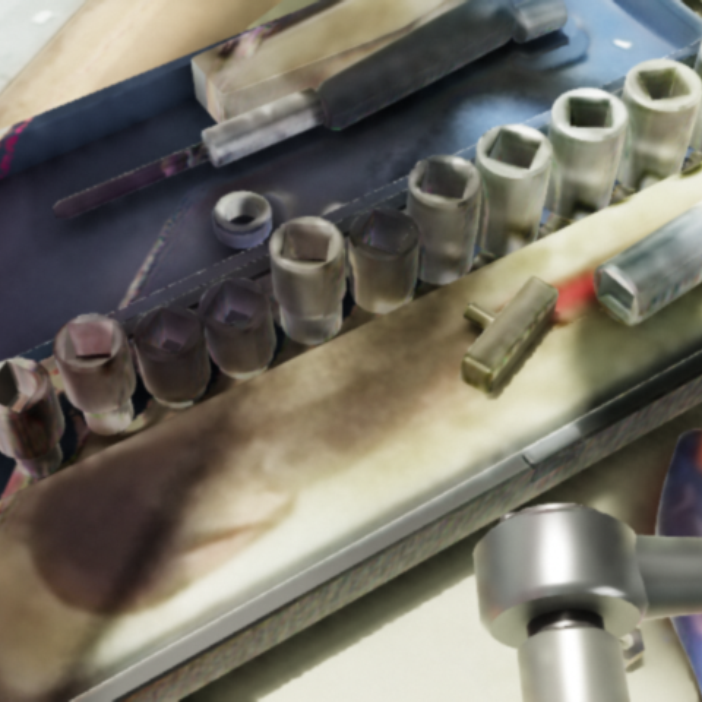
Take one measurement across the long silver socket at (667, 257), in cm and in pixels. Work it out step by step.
Physical size ≈ 2.0 cm
Endpoints: (651, 232), (688, 289)
Size in pixels = √((688 - 651)² + (289 - 232)²) = 68 px
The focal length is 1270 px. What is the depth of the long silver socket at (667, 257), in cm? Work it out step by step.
Distance from the camera = focal length · physical size / size in pixels = 1270 · 2.0 / 68 = 37.4 cm
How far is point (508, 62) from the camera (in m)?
0.47
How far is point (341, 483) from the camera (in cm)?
35.4
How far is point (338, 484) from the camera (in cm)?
35.3
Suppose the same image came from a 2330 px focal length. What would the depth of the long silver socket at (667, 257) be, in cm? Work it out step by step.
Distance from the camera = focal length · physical size / size in pixels = 2330 · 2.0 / 68 = 68.5 cm
